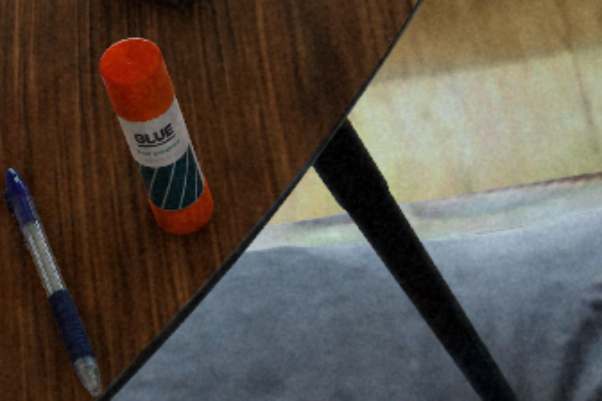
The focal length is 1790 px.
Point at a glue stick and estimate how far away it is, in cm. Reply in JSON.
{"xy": [176, 185], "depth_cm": 79.3}
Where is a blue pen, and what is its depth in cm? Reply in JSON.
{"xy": [85, 362], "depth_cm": 77.0}
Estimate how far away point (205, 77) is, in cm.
88.1
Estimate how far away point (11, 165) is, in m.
0.877
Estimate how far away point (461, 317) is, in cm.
111.1
